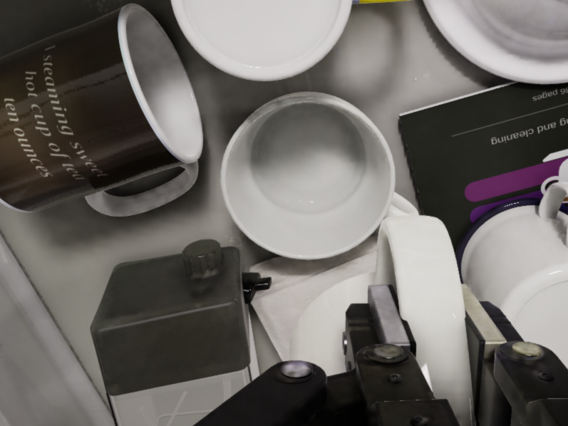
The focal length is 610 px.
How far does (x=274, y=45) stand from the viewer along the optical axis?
0.27m

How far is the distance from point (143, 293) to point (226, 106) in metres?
0.13

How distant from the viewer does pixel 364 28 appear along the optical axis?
0.36 metres

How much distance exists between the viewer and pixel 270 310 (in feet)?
1.31

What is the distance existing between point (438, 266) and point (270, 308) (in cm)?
26.2

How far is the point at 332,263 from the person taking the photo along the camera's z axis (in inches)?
15.57

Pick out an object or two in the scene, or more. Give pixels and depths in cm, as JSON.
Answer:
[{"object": "white teacup", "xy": [313, 201], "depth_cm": 39.5}, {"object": "dark brown cylinder", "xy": [59, 118], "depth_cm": 29.8}]

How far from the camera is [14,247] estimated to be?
426 millimetres

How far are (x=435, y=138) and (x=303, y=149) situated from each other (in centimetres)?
8.3

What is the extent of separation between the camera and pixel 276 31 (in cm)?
26.9

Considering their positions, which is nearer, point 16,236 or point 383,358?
point 383,358

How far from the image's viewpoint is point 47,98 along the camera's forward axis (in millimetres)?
298

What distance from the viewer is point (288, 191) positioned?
0.39 meters

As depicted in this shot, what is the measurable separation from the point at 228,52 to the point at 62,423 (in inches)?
12.12

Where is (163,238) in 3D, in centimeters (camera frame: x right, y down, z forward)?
(-8.2, 1.7, 41.9)

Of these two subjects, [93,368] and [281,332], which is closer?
[281,332]

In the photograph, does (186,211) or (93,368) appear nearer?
(186,211)

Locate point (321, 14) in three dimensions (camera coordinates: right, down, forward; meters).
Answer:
(0.016, -0.088, 0.265)
